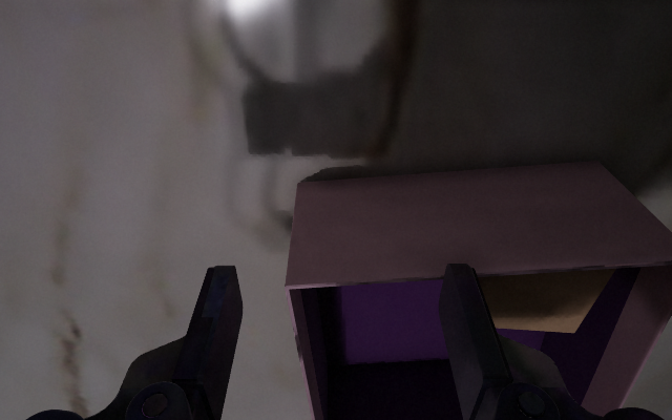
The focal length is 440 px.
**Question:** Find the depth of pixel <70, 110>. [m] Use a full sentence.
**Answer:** In this image, the depth of pixel <70, 110> is roughly 0.187 metres.

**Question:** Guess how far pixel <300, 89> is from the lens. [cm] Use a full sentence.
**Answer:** The distance between the lens and pixel <300, 89> is 18.3 centimetres.

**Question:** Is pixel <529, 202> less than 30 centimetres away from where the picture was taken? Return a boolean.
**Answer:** true

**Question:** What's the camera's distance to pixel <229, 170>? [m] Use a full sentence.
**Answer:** The z-distance from the camera to pixel <229, 170> is 0.205 metres.

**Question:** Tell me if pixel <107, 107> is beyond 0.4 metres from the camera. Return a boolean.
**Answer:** false

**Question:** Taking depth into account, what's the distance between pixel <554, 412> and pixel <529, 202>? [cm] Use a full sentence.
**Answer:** Pixel <529, 202> lies at a distance from pixel <554, 412> of about 10.9 centimetres.

